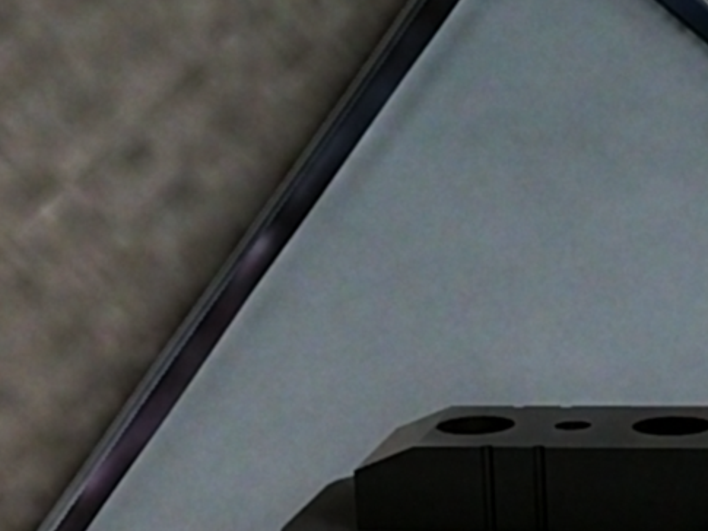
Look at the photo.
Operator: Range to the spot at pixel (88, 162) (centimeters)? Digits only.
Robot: 22.1
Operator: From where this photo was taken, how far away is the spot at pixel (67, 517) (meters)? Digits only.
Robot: 0.220
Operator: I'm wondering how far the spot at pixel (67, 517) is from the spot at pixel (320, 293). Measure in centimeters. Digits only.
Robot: 4.2
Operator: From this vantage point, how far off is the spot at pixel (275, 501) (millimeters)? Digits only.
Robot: 228
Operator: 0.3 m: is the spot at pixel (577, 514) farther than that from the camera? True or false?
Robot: False
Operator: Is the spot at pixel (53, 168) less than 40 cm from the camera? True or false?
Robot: True
